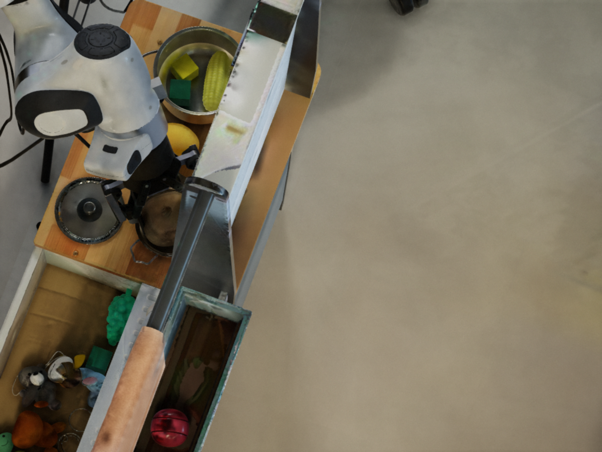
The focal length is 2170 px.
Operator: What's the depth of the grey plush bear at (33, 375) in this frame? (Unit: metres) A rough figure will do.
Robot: about 3.0 m
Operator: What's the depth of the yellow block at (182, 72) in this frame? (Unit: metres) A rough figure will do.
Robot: about 3.1 m
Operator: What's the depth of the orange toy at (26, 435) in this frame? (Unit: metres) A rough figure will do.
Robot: about 3.0 m
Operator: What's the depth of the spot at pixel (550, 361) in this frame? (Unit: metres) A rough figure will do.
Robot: about 3.6 m
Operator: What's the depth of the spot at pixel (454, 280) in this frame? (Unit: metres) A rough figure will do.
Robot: about 3.7 m
